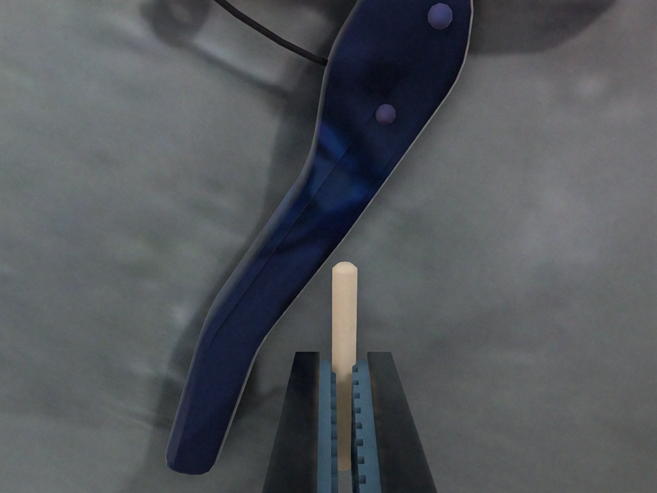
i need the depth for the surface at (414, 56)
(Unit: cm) Around 12 cm
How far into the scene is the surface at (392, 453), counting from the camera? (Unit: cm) Around 10 cm
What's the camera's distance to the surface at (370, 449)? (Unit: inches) Around 4 in
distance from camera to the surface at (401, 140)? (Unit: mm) Around 128 mm
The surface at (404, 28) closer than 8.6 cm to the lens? No
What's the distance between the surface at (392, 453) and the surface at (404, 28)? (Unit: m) Around 0.07 m
